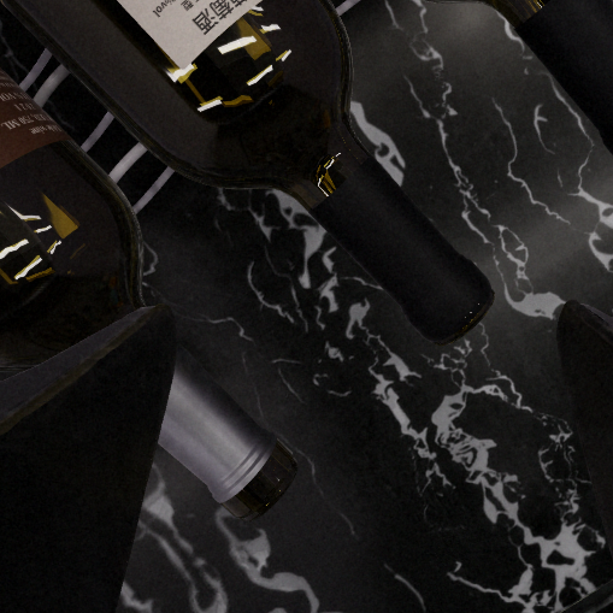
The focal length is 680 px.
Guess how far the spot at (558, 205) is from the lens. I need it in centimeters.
36.1 cm

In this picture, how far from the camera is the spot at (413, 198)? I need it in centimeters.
36.3 cm

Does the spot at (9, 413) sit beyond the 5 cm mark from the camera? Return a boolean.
true

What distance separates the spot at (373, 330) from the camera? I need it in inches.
15.0 in

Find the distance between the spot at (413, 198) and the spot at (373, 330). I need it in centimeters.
7.7 cm

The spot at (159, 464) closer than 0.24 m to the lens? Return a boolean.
false

